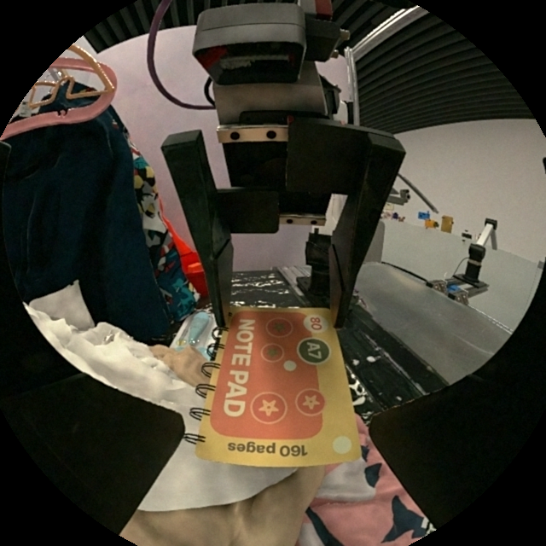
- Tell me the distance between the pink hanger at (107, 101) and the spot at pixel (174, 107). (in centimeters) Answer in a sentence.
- The actual distance between the pink hanger at (107, 101) and the spot at pixel (174, 107) is close to 46.5 centimetres.
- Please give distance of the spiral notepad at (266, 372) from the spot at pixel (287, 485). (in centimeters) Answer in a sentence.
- As the crow flies, the spiral notepad at (266, 372) to the spot at pixel (287, 485) is 9.6 centimetres.
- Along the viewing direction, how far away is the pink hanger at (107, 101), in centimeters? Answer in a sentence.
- Measured from the camera, the pink hanger at (107, 101) is 13.0 centimetres away.
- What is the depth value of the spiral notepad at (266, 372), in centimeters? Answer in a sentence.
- In this image, the depth of the spiral notepad at (266, 372) is roughly 10.6 centimetres.
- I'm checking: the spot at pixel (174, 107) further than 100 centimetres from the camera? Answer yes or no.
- No.
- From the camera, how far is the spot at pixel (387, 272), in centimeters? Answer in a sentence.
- The depth of the spot at pixel (387, 272) is 73.7 centimetres.
